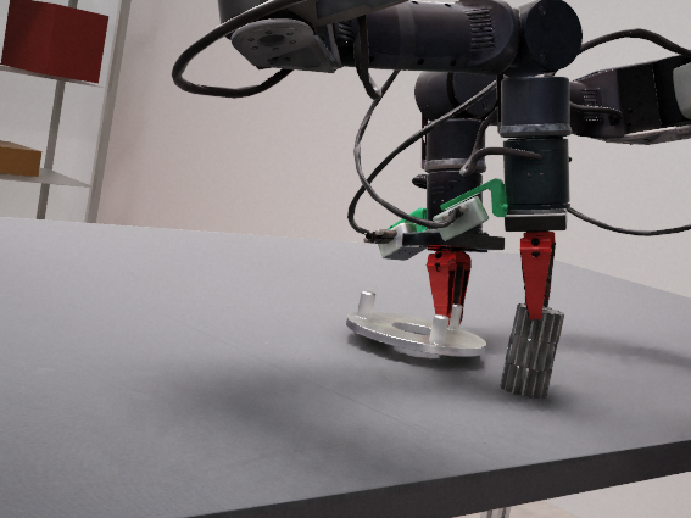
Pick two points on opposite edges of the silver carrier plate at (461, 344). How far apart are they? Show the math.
Actual size ≈ 12.7 cm
Opposite edges: (347, 314), (469, 332)
Size in pixels = √((469 − 347)² + (332 − 314)²) = 123 px
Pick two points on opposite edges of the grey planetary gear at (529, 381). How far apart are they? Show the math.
Actual size ≈ 4.1 cm
Opposite edges: (502, 376), (548, 385)
Size in pixels = √((548 − 502)² + (385 − 376)²) = 47 px
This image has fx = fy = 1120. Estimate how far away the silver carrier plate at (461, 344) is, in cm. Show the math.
Distance = focal length × actual size ÷ size in pixels = 1120 × 12.7 ÷ 123 = 115.6 cm
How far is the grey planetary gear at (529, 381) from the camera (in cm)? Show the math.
Distance = focal length × actual size ÷ size in pixels = 1120 × 4.1 ÷ 47 = 97.7 cm
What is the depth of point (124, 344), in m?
0.897
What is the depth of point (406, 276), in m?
1.591
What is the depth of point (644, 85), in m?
1.243
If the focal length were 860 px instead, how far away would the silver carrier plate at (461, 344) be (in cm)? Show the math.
Distance = focal length × actual size ÷ size in pixels = 860 × 12.7 ÷ 123 = 88.8 cm
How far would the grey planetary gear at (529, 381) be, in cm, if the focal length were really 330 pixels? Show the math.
Distance = focal length × actual size ÷ size in pixels = 330 × 4.1 ÷ 47 = 28.8 cm
